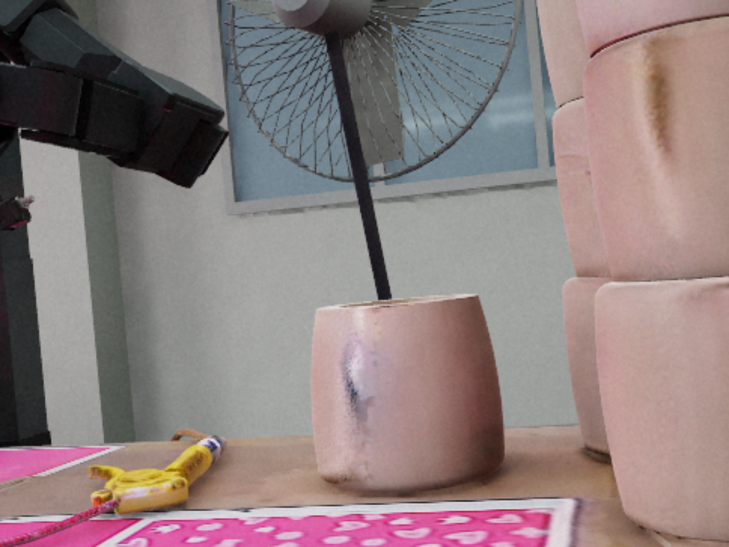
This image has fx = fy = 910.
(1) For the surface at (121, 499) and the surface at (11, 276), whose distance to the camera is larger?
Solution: The surface at (11, 276).
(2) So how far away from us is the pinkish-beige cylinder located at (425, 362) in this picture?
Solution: 61.5 cm.
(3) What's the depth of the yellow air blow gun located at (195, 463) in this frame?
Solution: 70.6 cm.
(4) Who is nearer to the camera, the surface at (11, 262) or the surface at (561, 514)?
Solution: The surface at (561, 514).
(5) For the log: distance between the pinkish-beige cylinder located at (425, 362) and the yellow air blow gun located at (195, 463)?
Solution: 21.3 cm.
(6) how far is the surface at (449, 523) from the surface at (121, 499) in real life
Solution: 23.1 cm.
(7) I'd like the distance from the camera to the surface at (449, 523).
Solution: 54.1 cm.
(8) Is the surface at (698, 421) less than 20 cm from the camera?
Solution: Nope.
